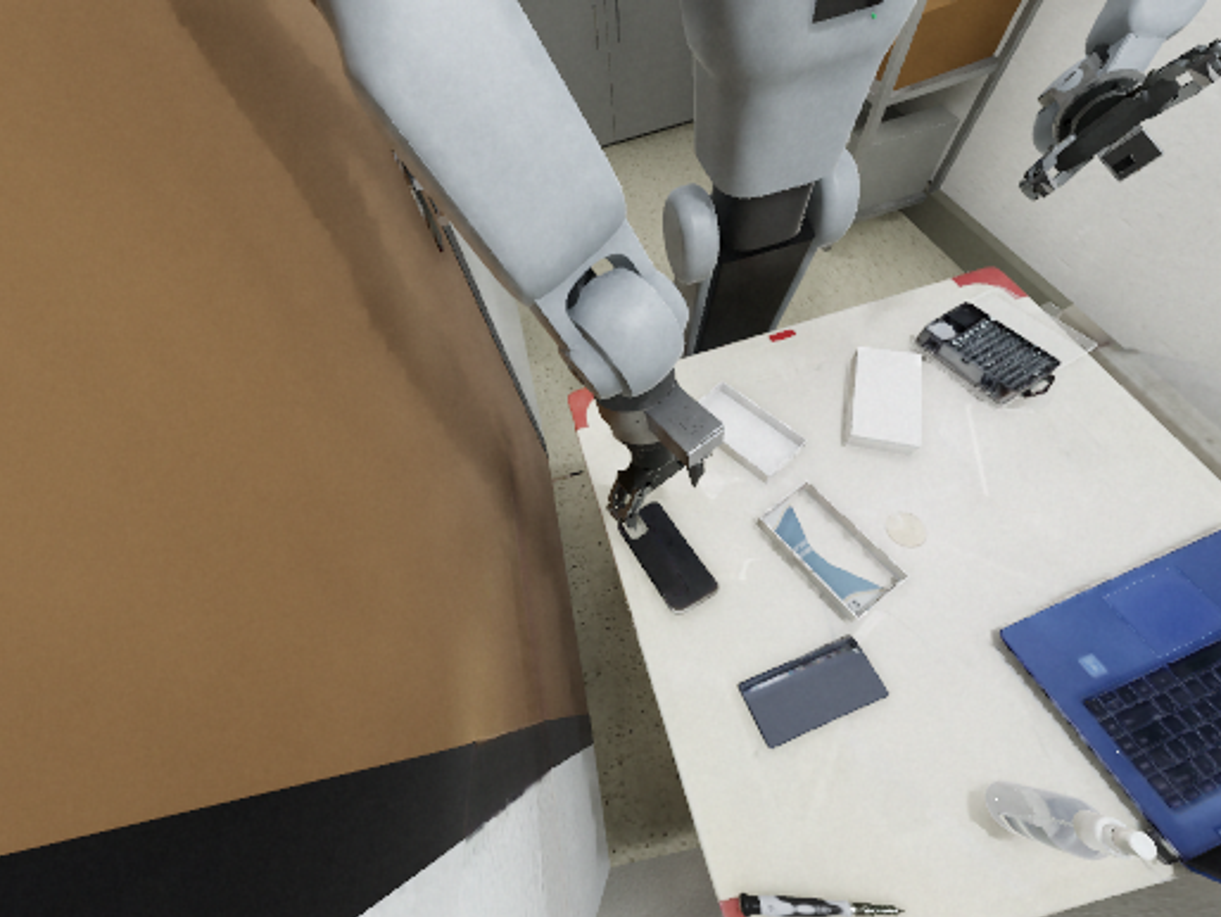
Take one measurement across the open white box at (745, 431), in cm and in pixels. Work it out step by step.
Real size ~ 9.6 cm
Endpoints: (727, 456), (763, 409)
Size in the image = sqrt((763 - 727)**2 + (456 - 409)**2) = 59 px
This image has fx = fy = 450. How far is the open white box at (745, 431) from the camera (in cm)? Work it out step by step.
Depth = focal length * real size / size in the image = 450 * 9.6 / 59 = 73.2 cm
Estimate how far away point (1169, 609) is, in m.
0.51
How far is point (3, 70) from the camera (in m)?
0.17
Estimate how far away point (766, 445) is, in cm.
68.8
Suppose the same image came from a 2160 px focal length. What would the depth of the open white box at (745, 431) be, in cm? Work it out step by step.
Depth = focal length * real size / size in the image = 2160 * 9.6 / 59 = 351.5 cm
